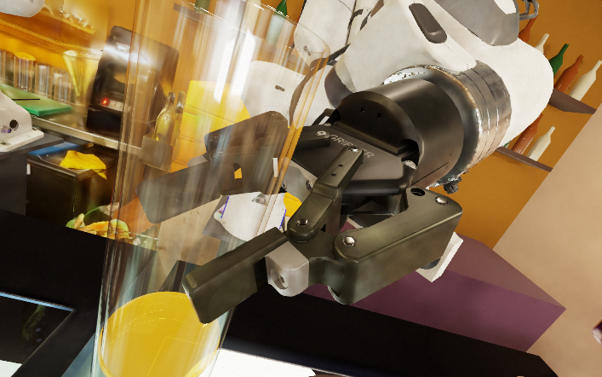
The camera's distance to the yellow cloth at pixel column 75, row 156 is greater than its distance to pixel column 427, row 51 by 984 millimeters.
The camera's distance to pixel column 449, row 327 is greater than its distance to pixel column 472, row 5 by 1392 millimeters.
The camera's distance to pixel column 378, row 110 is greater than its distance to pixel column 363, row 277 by 56 millimeters.
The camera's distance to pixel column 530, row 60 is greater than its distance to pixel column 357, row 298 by 119 millimeters.
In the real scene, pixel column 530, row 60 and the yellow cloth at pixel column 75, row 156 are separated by 1488 millimeters, point to point.
